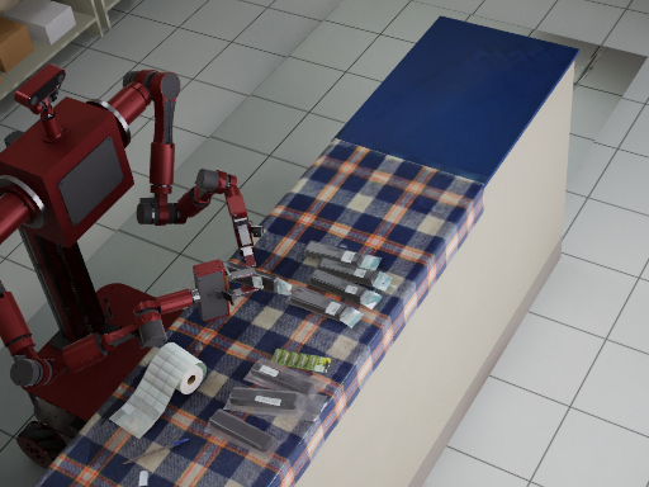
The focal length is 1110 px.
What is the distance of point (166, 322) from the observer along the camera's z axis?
12.719 ft

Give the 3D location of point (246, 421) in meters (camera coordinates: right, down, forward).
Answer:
(-0.192, 0.439, 2.726)

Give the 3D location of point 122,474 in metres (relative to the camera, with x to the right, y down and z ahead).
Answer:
(-0.485, 0.555, 2.651)

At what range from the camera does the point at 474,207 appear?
3237mm

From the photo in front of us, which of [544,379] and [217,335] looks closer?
[217,335]

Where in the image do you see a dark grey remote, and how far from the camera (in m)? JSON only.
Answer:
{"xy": [244, 434], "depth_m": 2.670}

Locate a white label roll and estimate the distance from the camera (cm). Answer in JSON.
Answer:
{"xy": [166, 378], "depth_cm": 276.7}

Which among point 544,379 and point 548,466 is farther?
point 544,379

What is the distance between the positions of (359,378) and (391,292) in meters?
0.263

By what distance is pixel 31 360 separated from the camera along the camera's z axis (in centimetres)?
274.5

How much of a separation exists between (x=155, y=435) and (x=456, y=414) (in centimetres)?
139.0

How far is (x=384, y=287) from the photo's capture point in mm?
2974

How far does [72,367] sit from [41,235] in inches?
20.72

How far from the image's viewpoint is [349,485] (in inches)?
121.83

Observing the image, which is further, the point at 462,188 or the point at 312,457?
the point at 462,188

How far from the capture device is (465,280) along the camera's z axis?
11.266 feet

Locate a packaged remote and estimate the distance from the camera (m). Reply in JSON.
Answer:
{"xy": [332, 266], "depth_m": 3.037}

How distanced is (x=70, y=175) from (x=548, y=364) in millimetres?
1907

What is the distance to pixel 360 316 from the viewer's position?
2.905 metres

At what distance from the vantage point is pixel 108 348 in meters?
2.808
